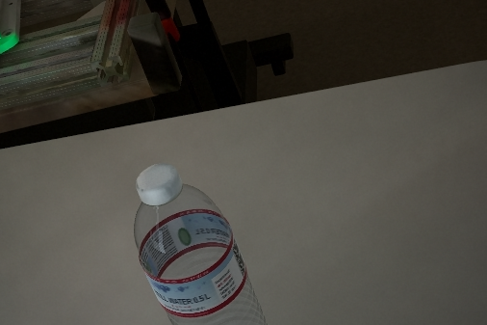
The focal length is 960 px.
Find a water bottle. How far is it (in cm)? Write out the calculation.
Position in the image: (209, 256)
Opposite edges: (150, 284), (239, 248)
Size in the image = √((239 − 150)² + (284 − 248)²) = 96 px
Actual size ≈ 6.3 cm
Distance = focal length × actual size ÷ size in the image = 960 × 6.3 ÷ 96 = 63.0 cm
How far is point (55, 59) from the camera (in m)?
1.171
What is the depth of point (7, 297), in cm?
85.6
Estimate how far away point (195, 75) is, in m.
2.093
